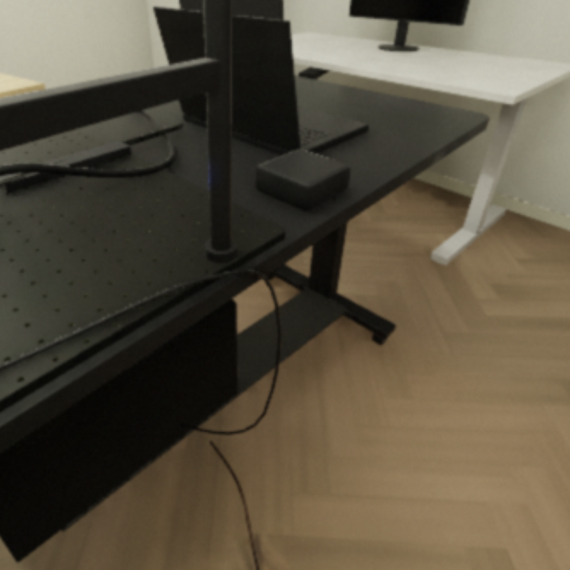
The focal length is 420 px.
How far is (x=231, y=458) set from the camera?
1.15m

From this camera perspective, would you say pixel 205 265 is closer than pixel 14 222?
Yes

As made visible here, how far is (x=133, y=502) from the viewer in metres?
1.04

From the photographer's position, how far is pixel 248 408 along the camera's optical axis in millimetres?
1259

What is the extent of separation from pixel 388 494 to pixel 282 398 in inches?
13.83

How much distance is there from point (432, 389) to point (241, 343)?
58.8 centimetres

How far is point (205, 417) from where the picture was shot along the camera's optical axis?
1110mm

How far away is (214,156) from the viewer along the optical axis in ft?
1.36

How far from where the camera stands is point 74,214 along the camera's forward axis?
55.4 cm

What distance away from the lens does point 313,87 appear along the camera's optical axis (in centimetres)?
122.1

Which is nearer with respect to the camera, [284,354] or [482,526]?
[482,526]

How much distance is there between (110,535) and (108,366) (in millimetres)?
794

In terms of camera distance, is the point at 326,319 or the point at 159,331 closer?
the point at 159,331

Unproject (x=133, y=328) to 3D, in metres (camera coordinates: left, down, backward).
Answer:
(0.152, 0.042, -0.414)

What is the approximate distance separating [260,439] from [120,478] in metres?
0.37

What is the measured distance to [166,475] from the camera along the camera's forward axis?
1.09m

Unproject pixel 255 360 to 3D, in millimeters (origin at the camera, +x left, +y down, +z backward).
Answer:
(95, 215, -1273)
